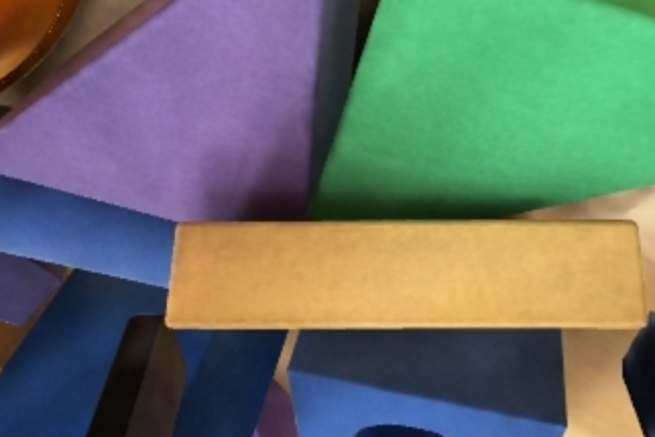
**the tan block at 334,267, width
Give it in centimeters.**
1.6 cm

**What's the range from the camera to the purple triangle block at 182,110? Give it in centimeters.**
10.1 cm

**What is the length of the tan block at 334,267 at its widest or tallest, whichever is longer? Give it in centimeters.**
7.3 cm

